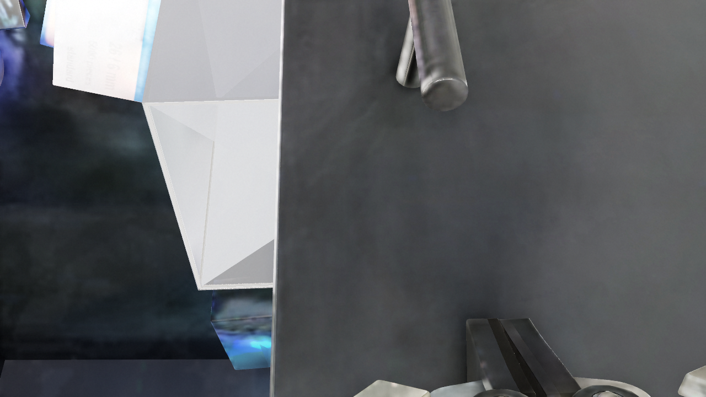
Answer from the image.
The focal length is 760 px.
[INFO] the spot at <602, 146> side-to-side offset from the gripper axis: Right by 1.8 in.
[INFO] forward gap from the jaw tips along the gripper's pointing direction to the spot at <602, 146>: 2.7 in.
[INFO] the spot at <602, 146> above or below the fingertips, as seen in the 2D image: Above.
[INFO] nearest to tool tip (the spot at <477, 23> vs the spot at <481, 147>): The spot at <481, 147>.
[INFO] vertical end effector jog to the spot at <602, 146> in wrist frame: Up by 1.5 in.
